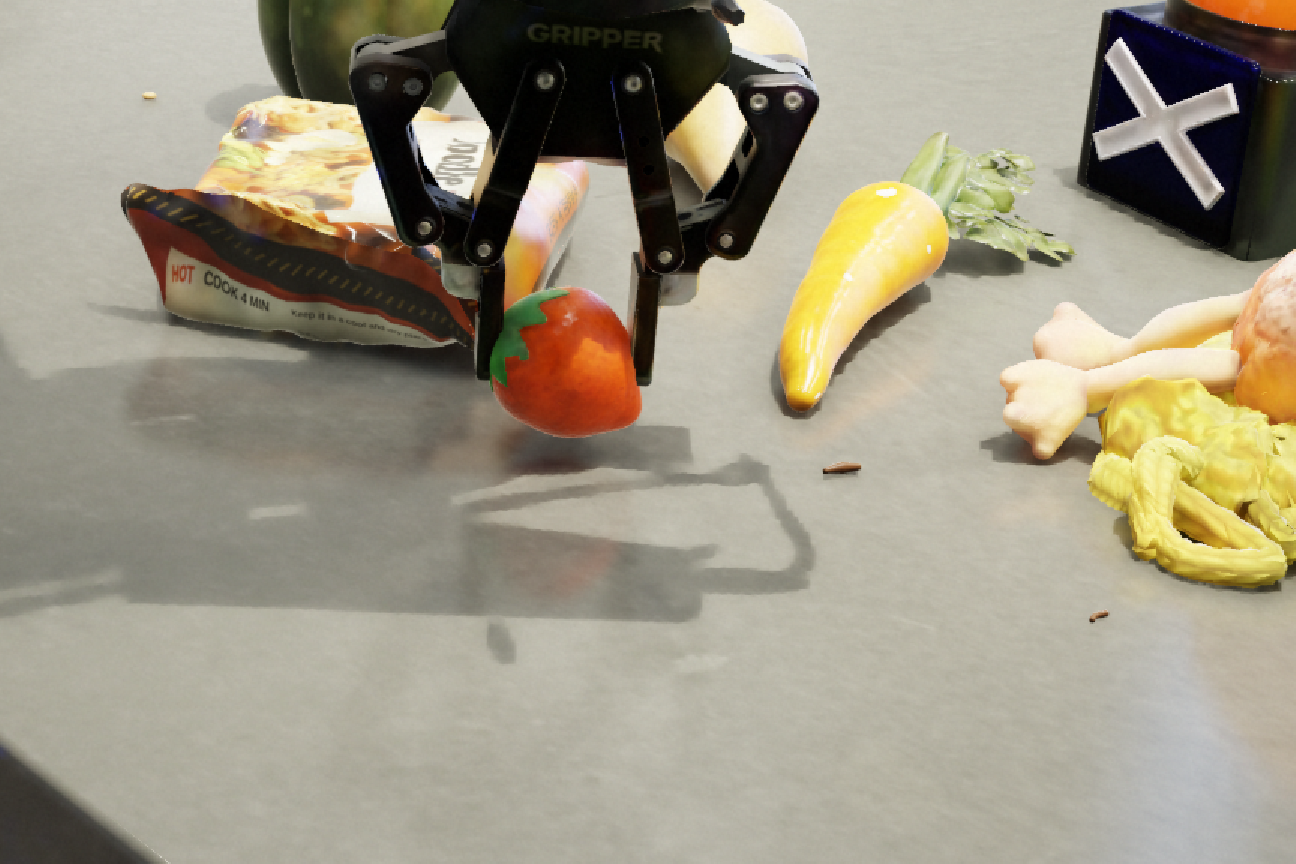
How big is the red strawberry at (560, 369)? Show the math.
Actual span ≈ 4.6 cm
Endpoints: (543, 289), (576, 437)
Span in the image = √((576 − 543)² + (437 − 289)²) = 152 px
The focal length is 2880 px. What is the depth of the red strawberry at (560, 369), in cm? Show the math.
Distance = focal length × actual span ÷ span in the image = 2880 × 4.6 ÷ 152 = 87.2 cm
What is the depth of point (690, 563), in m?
0.82
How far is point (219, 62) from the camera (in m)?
1.21
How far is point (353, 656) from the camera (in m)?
0.76
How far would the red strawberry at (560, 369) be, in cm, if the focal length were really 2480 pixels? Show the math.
Distance = focal length × actual span ÷ span in the image = 2480 × 4.6 ÷ 152 = 75.1 cm
